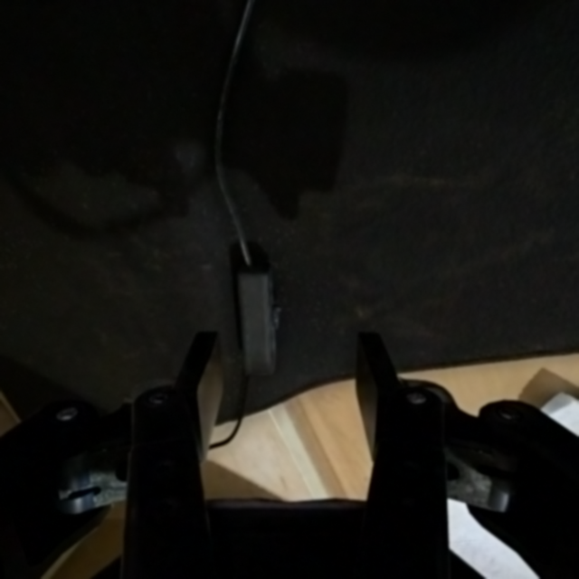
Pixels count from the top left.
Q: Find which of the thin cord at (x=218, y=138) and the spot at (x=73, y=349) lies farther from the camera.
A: I'd go with the spot at (x=73, y=349).
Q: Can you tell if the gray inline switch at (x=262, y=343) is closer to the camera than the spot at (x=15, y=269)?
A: yep
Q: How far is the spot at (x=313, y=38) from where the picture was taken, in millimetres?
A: 193 millimetres or so.
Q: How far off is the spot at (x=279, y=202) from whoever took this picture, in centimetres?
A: It's about 22.8 centimetres away.
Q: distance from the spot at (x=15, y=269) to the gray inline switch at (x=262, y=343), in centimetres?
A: About 17.3 centimetres apart.
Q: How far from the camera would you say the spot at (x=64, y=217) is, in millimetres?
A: Close to 250 millimetres.
